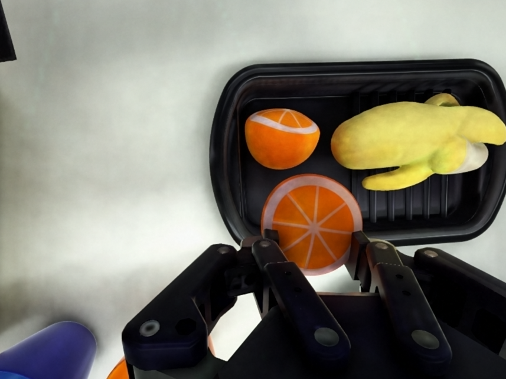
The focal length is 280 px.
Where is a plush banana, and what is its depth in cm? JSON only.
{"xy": [459, 140], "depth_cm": 19.3}
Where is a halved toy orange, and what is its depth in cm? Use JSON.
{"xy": [311, 202], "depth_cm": 14.1}
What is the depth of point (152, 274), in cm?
25.3
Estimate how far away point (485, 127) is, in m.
0.201
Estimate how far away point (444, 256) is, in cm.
11.6
